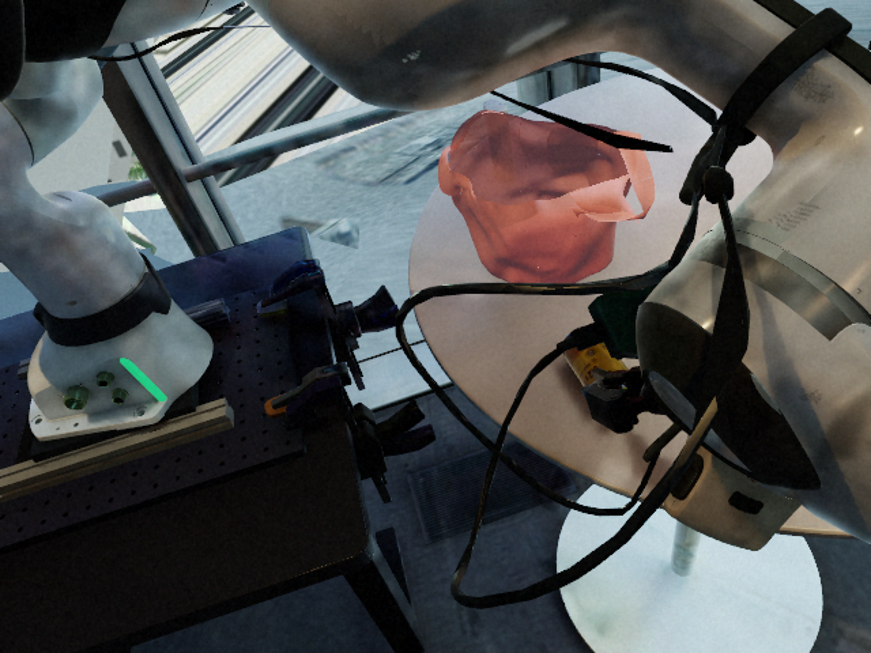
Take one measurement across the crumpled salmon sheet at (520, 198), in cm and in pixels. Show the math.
True size: about 23.2 cm
Edge pixels: (438, 171), (614, 230)
Size in the image = sqrt((614 - 438)^2 + (230 - 171)^2) = 186 px
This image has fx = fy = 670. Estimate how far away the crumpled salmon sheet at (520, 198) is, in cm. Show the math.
Depth = focal length * true size / size in the image = 670 * 23.2 / 186 = 83.6 cm
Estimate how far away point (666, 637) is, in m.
1.495
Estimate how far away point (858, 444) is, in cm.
26.3
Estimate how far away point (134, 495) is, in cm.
73.0
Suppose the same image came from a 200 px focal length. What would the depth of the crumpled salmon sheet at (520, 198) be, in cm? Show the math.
Depth = focal length * true size / size in the image = 200 * 23.2 / 186 = 24.9 cm
